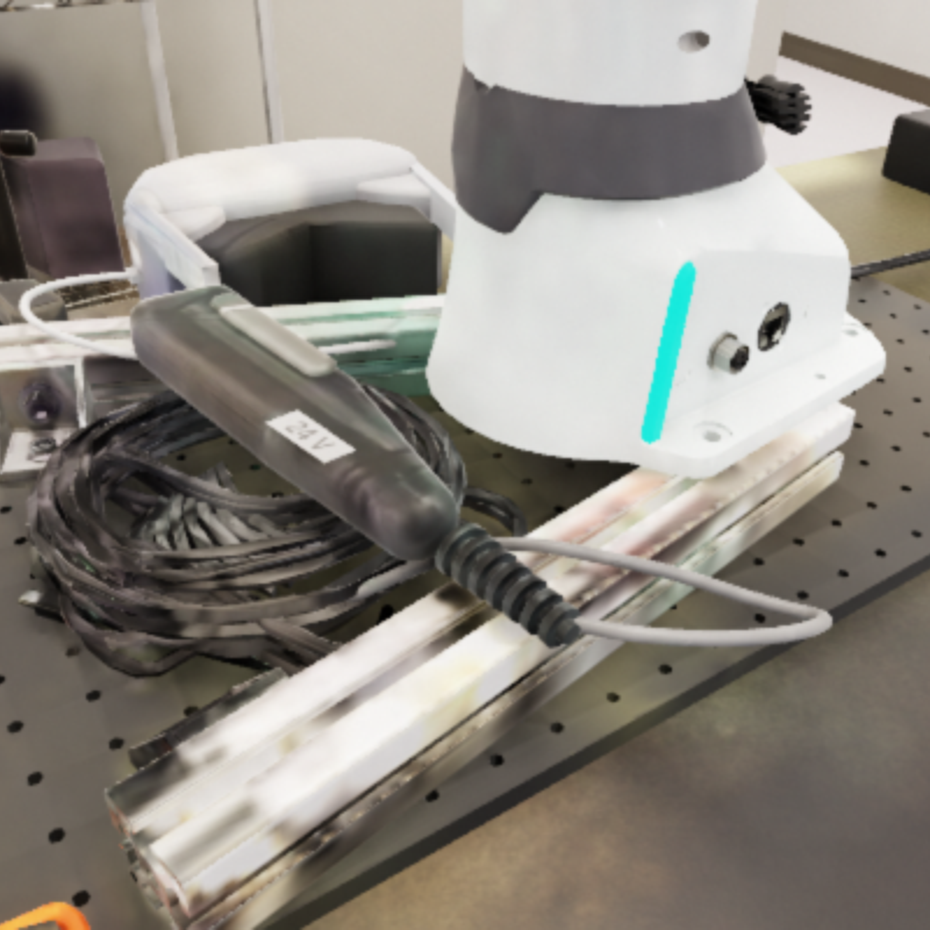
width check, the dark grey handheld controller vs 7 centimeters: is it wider No.
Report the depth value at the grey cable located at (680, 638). ~31.4 centimeters.
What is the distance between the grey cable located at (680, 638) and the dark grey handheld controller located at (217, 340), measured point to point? ~23.2 centimeters.
